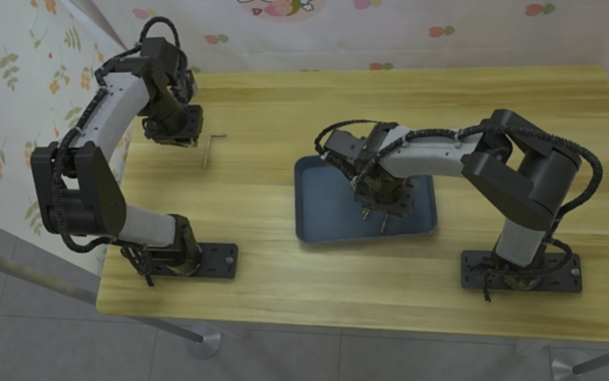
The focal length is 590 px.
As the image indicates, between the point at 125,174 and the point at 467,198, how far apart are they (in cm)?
71.5

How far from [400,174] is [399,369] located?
1052 mm

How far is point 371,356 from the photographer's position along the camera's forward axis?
1.747 m

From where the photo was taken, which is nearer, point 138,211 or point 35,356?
point 138,211

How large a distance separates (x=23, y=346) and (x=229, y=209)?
3.974 ft

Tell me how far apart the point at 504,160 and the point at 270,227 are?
562 mm

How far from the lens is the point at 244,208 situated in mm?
1184

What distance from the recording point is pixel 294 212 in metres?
1.160

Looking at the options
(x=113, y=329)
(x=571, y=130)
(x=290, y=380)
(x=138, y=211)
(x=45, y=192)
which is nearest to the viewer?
(x=45, y=192)

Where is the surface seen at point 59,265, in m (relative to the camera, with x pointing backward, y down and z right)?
(-2.056, 0.261, -0.858)

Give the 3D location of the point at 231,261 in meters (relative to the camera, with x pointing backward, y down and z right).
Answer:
(-1.122, 0.136, -0.140)

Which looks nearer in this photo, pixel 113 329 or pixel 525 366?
pixel 525 366

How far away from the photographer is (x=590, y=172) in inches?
42.49

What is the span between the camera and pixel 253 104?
4.170ft

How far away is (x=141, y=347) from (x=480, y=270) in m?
1.251

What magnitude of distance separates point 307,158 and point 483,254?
0.376 meters

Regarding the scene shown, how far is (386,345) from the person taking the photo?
1.750 m

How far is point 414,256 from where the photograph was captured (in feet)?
3.554

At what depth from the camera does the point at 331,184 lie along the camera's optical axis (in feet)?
3.822

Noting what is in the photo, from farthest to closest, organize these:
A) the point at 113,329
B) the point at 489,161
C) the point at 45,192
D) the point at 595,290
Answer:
the point at 113,329 → the point at 595,290 → the point at 45,192 → the point at 489,161

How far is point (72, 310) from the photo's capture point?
6.506 ft

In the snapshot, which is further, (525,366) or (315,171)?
(525,366)

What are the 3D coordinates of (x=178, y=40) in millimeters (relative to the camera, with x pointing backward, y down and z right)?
(-1085, -276, -234)
